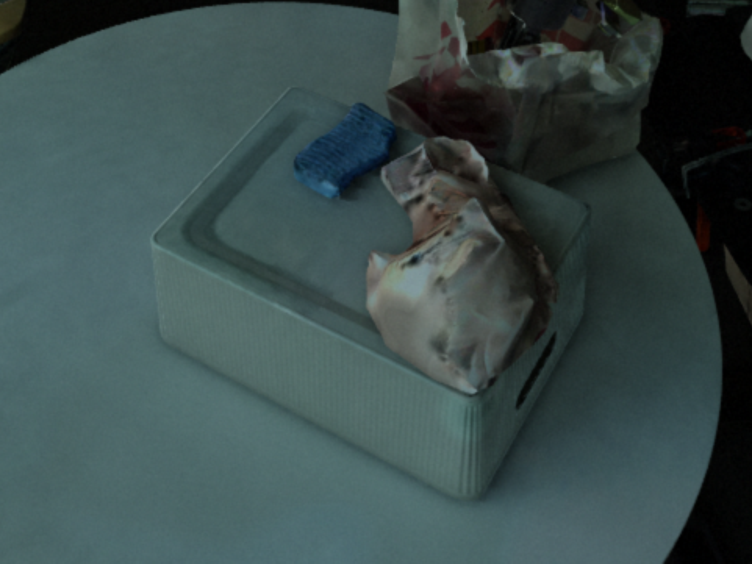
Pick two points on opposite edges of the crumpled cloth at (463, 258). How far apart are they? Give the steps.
Real span ≈ 16.0 cm
Edges: (370, 316), (522, 223)
Span in the image = √((522 - 370)² + (316 - 223)²) = 178 px
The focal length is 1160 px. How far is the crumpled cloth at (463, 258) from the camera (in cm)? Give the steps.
Depth = focal length × real span / span in the image = 1160 × 16.0 / 178 = 104.3 cm
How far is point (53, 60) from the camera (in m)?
1.567
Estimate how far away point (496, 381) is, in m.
1.013
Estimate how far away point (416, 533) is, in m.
1.066
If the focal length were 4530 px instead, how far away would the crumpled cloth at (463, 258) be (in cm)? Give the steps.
Depth = focal length × real span / span in the image = 4530 × 16.0 / 178 = 407.2 cm
